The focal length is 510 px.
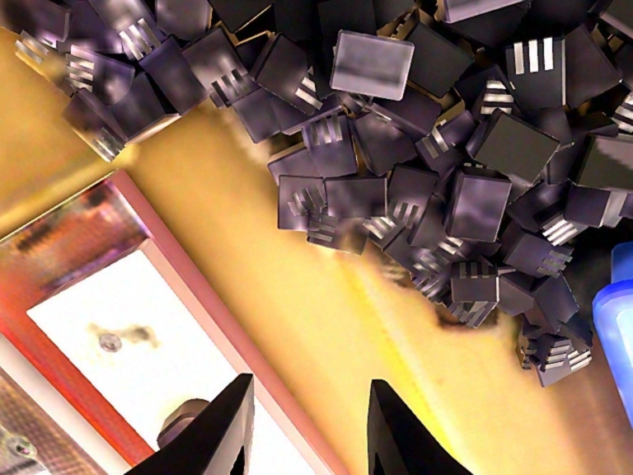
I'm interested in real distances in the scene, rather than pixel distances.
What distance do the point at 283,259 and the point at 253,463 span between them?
7.0 cm

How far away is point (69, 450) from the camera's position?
171mm

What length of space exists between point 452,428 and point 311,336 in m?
0.065

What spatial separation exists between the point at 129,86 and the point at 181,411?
0.095m

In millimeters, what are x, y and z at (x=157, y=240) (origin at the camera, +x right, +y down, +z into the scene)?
(-46, 1, 148)

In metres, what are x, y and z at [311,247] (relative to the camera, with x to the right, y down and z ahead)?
(-0.002, 0.003, 0.159)

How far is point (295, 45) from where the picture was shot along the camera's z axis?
4.68 inches

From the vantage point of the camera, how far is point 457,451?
0.193m

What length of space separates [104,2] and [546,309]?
0.467 ft

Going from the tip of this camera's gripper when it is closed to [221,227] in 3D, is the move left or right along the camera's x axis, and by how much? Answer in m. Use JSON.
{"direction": "left", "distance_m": 0.028}

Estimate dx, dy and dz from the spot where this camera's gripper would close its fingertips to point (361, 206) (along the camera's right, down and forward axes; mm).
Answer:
(13, -44, 28)

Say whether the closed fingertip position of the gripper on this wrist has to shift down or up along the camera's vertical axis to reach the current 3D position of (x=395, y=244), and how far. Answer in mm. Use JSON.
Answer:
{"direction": "up", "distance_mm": 34}

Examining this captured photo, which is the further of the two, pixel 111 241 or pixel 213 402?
pixel 111 241

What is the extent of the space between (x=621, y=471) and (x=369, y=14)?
191mm

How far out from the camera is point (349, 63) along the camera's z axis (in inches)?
4.48

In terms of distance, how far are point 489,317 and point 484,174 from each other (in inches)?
2.39

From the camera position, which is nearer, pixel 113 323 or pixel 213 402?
pixel 213 402

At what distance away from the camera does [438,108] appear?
0.127 metres

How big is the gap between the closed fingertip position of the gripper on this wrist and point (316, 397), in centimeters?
7.5

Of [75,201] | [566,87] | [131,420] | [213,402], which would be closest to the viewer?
[213,402]

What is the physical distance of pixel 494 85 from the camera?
4.68 inches

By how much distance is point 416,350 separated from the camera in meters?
0.174

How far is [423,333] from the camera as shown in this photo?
0.561 feet

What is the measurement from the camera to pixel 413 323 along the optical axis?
17.0cm

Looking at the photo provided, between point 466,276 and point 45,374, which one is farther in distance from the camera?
point 45,374

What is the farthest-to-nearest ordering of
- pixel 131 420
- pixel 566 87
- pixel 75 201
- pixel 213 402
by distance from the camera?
pixel 131 420 > pixel 75 201 > pixel 566 87 > pixel 213 402

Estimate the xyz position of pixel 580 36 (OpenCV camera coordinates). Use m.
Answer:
(0.059, -0.045, 0.115)
